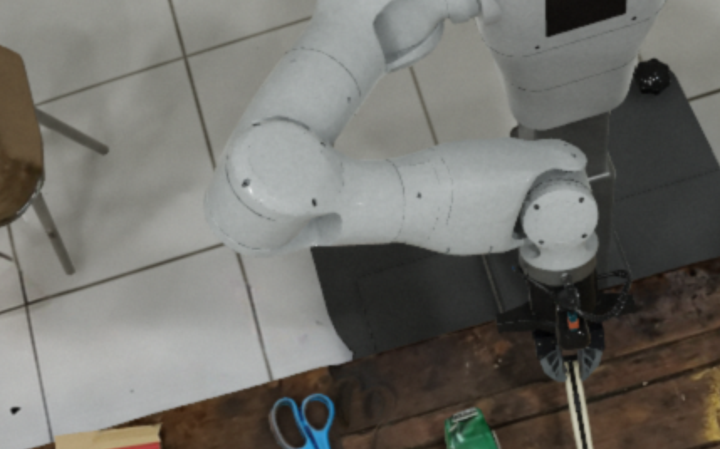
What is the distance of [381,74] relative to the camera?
1628 mm

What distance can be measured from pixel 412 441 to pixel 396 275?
0.849 meters

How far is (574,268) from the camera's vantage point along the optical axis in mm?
1663

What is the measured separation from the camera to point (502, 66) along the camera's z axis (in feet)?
5.891

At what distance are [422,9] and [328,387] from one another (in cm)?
54.2

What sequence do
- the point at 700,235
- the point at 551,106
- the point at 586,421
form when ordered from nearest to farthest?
the point at 586,421 → the point at 551,106 → the point at 700,235

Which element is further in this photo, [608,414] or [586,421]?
[608,414]

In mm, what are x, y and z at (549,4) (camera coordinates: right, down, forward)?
(194, -226, 1651)

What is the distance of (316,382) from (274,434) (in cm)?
8.5

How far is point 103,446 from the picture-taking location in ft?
6.441

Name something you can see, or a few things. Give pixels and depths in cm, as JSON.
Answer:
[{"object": "cream utility knife", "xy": [584, 429], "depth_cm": 177.5}, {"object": "blue scissors", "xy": [314, 434], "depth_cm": 193.8}]

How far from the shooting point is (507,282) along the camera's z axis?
265.3cm

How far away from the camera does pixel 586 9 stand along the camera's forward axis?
5.518 feet

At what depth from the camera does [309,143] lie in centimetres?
149.3

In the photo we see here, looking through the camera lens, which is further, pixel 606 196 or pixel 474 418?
pixel 606 196

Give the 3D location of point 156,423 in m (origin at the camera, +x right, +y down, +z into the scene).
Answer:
(-0.251, 0.246, 1.980)

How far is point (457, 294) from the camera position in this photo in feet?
8.983

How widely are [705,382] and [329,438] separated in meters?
0.456
